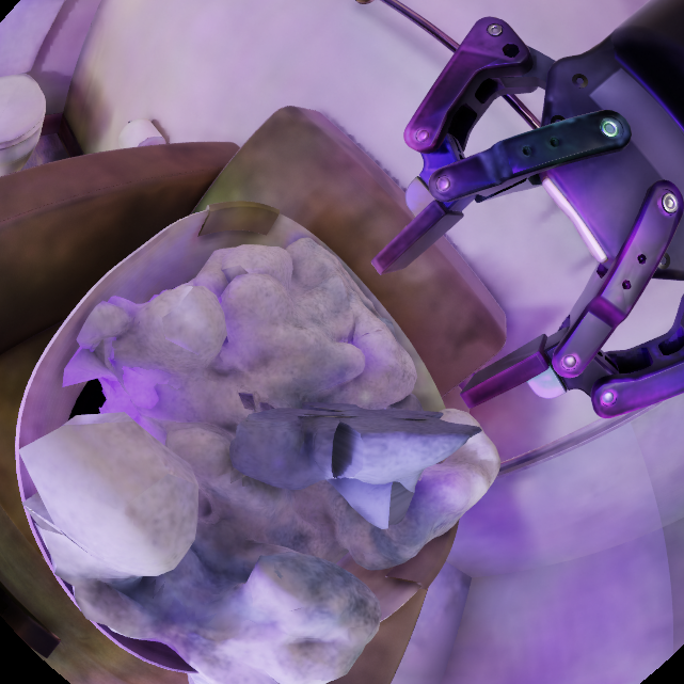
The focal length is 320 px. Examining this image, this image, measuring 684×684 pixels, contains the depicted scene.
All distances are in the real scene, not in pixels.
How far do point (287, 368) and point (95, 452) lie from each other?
0.623ft

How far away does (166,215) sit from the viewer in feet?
1.51

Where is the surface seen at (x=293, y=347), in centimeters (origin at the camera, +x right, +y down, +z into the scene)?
(-4.1, 0.5, 26.8)

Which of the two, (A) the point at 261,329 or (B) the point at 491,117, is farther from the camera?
(B) the point at 491,117

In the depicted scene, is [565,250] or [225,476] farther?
[565,250]

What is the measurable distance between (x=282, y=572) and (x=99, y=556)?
0.09m

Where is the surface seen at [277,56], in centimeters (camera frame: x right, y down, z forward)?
(-14.7, -60.7, 47.7)

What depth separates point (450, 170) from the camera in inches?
3.45

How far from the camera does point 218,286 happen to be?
0.814 ft

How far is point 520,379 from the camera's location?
9.8 cm

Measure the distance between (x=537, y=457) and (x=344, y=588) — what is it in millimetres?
778

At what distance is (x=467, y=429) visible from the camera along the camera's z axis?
0.550 feet

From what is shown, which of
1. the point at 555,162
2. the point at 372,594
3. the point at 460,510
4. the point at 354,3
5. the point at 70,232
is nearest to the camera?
the point at 555,162

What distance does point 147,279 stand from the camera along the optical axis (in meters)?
0.25

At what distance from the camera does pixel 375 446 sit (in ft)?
0.55

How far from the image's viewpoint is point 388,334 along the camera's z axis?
1.072 feet

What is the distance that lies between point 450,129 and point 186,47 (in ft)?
3.12
